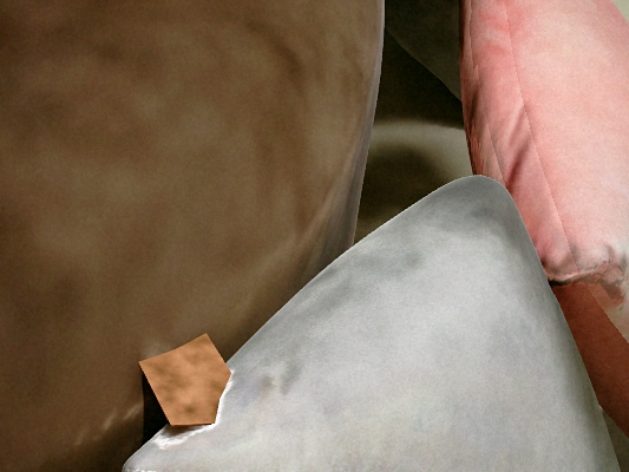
distance pixel (434, 420) to pixel (51, 4) (mm): 272
depth reading for pixel (470, 283) (mm): 1028
pixel (308, 5) depth estimate (mm): 1116
camera range to pixel (545, 470) (mm): 1029
pixel (545, 470)–pixel (76, 73) distance (mm): 276
depth of pixel (434, 420) (mm): 979
3D dist pixel (470, 283) to pixel (43, 453) (mm): 208
